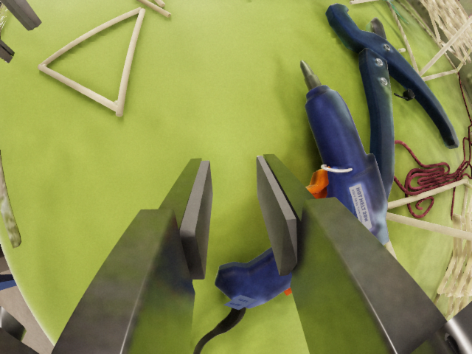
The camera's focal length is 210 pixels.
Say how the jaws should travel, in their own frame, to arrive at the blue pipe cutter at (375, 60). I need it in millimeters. right: 120 mm, up: 69 mm, forward: 78 mm
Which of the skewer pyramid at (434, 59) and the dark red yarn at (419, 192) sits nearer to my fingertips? the dark red yarn
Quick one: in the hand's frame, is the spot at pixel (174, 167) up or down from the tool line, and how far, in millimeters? down: 11 mm
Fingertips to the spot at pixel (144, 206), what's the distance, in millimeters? about 66 mm
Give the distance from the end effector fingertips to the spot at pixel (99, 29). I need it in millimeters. about 164 mm
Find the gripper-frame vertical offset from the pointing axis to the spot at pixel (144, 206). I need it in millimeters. down: 29 mm
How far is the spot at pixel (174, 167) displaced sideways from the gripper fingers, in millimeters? left: 33 mm
